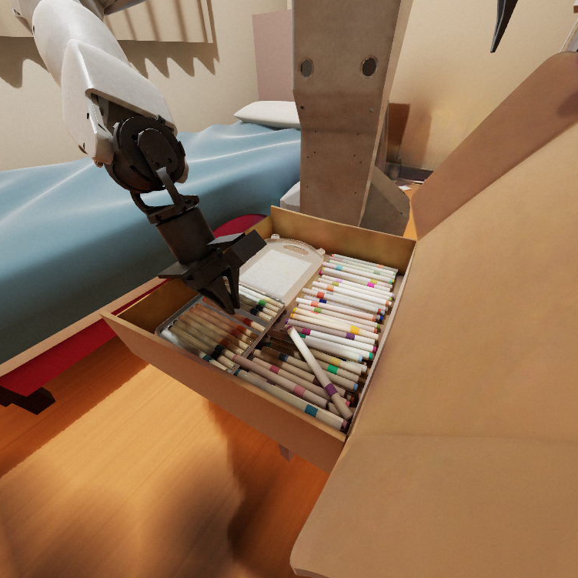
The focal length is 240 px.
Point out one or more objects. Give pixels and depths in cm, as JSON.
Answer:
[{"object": "white marker", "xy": [371, 300], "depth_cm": 38.5}]

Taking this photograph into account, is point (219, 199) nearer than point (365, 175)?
No

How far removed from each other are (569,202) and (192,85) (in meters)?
2.023

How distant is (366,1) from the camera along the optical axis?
38.6 cm

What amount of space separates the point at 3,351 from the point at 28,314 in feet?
0.313

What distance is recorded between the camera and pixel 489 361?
0.135 meters

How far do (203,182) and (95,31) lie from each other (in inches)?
22.19

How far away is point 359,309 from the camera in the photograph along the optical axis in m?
0.377

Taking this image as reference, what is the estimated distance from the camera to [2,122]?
39.82 inches

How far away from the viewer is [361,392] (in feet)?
0.965

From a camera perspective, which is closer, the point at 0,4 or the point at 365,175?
the point at 365,175

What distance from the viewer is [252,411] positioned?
237mm

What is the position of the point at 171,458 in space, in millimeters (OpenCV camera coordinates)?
(-313, 450, 635)

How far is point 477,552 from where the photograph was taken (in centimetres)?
6.8

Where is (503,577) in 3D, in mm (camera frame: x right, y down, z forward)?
(54, 73, 61)

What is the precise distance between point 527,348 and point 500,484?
0.240 feet

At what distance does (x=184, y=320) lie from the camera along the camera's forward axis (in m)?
0.365

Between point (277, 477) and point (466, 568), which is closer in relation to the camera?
point (466, 568)
